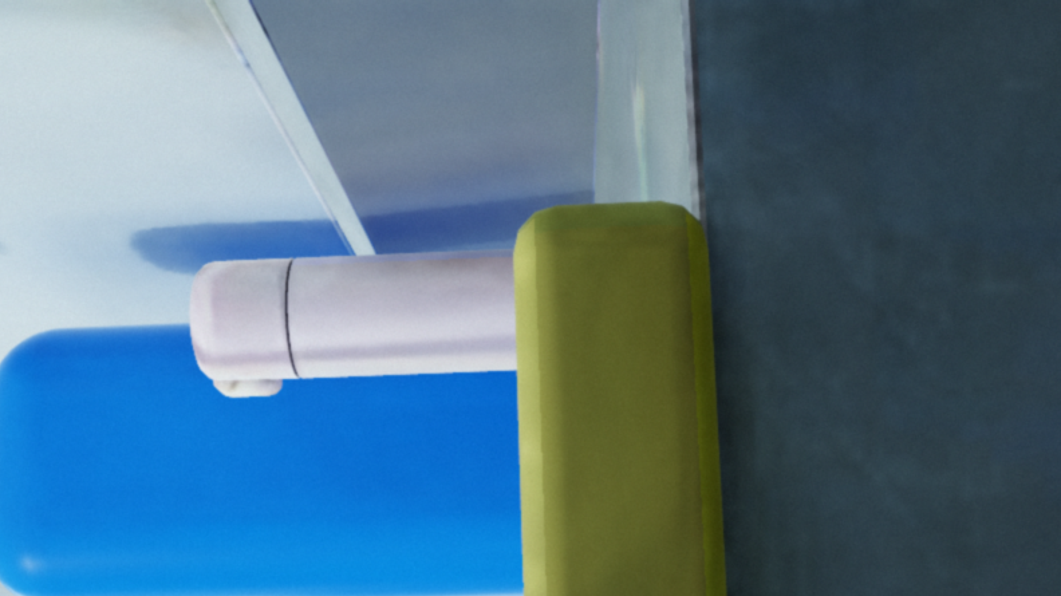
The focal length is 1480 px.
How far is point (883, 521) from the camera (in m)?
0.18
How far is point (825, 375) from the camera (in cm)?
18.1
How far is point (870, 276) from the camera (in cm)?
18.3
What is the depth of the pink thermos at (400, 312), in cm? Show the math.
Real size ≈ 6.0 cm
Opposite edges: (398, 253), (403, 374)
Size in the image = √((403 - 398)² + (374 - 253)²) = 121 px
Depth = focal length · real size / size in the image = 1480 · 6.0 / 121 = 73.4 cm
